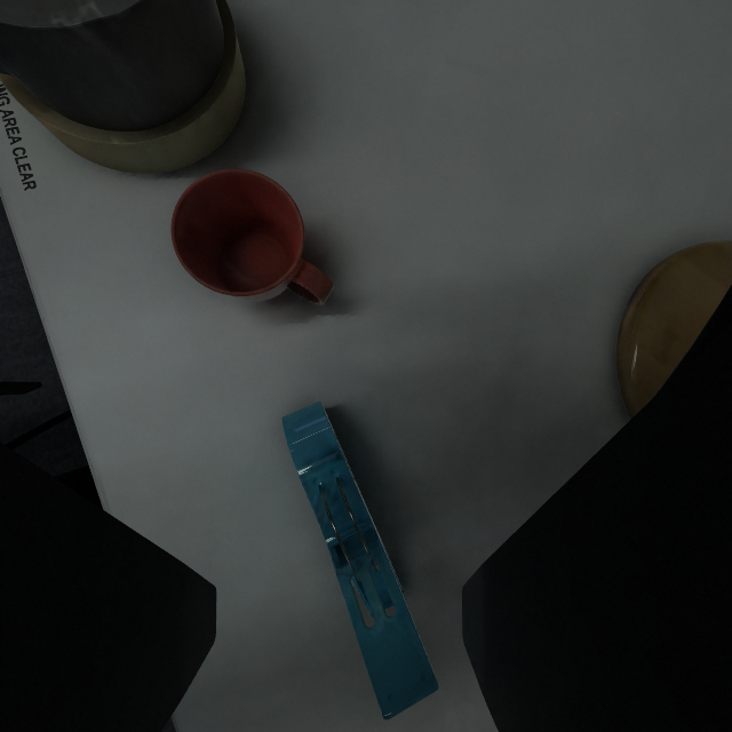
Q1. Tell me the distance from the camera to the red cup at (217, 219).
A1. 0.177 meters.

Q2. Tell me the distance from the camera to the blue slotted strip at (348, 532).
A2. 0.153 meters.

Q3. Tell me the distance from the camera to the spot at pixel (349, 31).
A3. 0.211 meters.

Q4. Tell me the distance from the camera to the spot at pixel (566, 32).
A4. 0.231 meters.

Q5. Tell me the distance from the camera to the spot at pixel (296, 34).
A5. 0.207 meters.

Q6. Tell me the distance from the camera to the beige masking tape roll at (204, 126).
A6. 0.178 meters.

